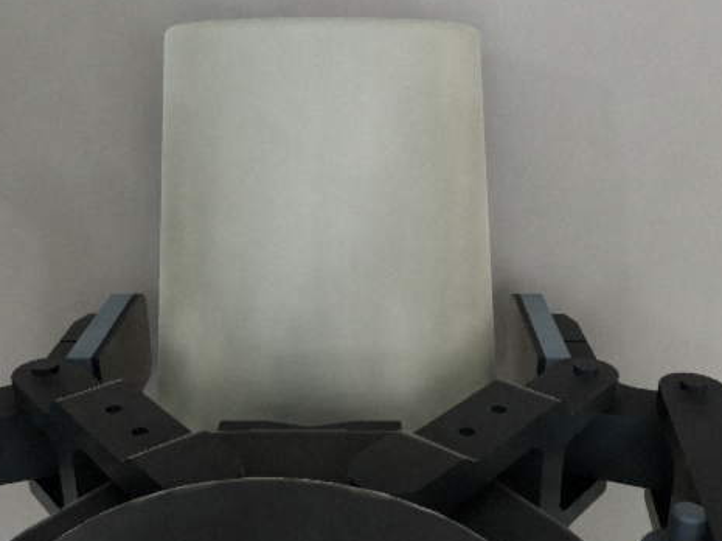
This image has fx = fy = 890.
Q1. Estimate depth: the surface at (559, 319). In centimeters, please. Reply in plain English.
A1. The surface at (559, 319) appears at a camera distance of 19.9 cm.

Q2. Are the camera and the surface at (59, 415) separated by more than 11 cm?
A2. yes

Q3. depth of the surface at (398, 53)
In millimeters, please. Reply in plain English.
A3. The surface at (398, 53) appears at a camera distance of 159 mm.

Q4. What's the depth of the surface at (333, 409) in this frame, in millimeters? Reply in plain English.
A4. Looking through the camera, the surface at (333, 409) is about 164 mm away.

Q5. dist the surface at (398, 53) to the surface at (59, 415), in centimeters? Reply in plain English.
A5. A straight line from the surface at (398, 53) to the surface at (59, 415) would be 8.5 cm long.

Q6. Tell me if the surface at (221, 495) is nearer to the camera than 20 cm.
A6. yes

